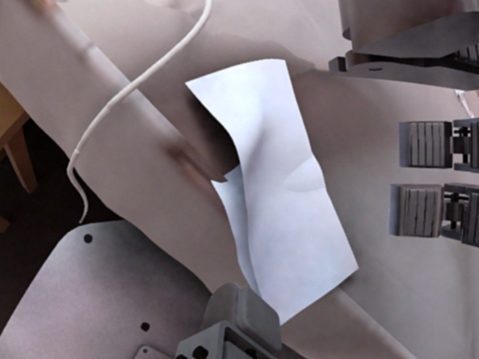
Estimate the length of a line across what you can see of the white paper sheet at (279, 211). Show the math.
Physical size ≈ 13.4 cm
Edges: (228, 67), (312, 303)
Apparent size = √((312 - 228)² + (303 - 67)²) = 251 px
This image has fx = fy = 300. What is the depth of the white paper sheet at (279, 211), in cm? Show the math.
Distance from the camera = focal length · physical size / apparent size = 300 · 13.4 / 251 = 16.0 cm
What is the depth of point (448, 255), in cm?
29.0
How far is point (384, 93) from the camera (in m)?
0.27
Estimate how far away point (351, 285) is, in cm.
18.4
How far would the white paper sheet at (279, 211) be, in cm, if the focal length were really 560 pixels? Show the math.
Distance from the camera = focal length · physical size / apparent size = 560 · 13.4 / 251 = 29.9 cm
